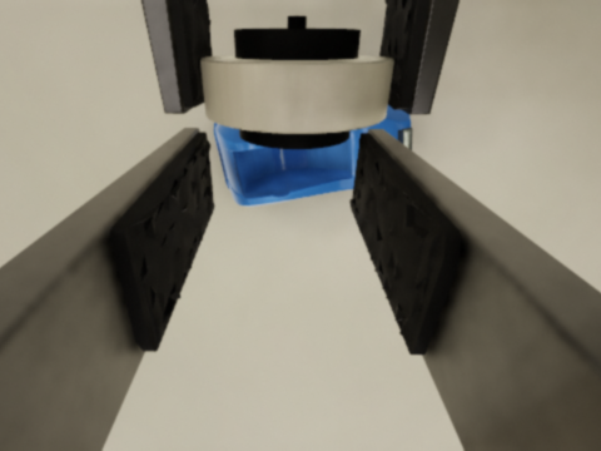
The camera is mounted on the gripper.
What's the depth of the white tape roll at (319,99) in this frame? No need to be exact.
6 cm

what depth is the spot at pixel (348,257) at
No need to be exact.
24 cm

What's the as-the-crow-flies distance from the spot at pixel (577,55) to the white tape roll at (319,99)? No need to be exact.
20 cm

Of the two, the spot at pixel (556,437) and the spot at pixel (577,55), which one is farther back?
the spot at pixel (577,55)

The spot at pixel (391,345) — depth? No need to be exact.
28 cm

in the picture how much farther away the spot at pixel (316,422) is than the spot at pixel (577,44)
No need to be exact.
16 cm

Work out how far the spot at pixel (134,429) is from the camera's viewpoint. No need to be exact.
33 cm

